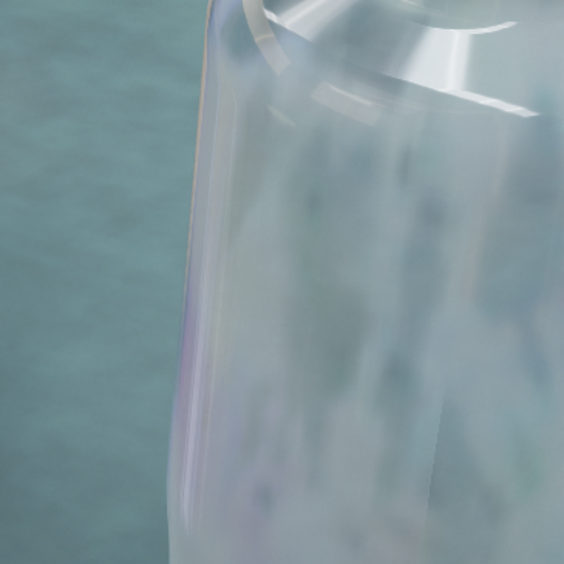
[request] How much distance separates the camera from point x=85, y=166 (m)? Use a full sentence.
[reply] From the viewpoint of this photo, point x=85, y=166 is 0.617 m away.
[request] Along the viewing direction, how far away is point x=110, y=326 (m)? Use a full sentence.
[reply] In this image, the depth of point x=110, y=326 is roughly 0.577 m.
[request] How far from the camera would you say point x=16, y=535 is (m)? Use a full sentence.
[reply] The estimated depth of point x=16, y=535 from the camera is 0.530 m.
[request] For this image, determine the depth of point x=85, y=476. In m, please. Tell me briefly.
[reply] Along the camera's viewing axis, point x=85, y=476 is 0.543 m out.
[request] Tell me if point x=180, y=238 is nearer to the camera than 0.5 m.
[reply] No.
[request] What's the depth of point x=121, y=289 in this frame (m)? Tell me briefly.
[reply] The scene depth at point x=121, y=289 is 0.586 m.
